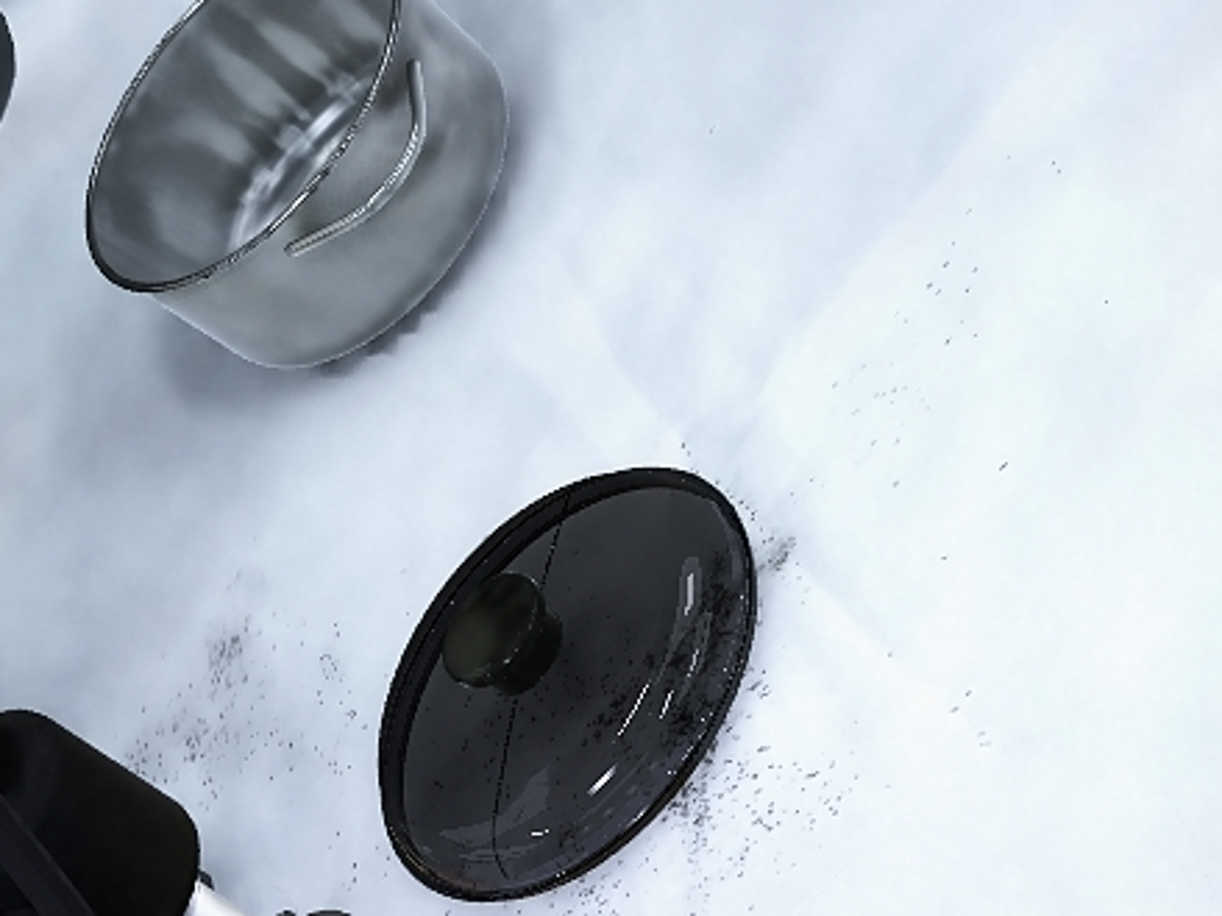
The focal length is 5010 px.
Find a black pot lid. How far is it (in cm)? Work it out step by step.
Pixel: (544, 789)
Edges: (428, 887), (701, 478)
Size in the image = sqrt((701 - 428)^2 + (887 - 478)^2) = 492 px
Physical size: about 12.3 cm
Depth = focal length * physical size / size in the image = 5010 * 12.3 / 492 = 125.2 cm
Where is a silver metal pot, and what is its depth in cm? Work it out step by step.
Pixel: (288, 121)
Edges: (156, 301), (445, 12)
Size in the image = sqrt((445 - 156)^2 + (301 - 12)^2) = 409 px
Physical size: about 11.4 cm
Depth = focal length * physical size / size in the image = 5010 * 11.4 / 409 = 139.6 cm
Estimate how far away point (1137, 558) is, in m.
1.15
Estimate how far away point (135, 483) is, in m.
1.46
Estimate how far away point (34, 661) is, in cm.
144.5
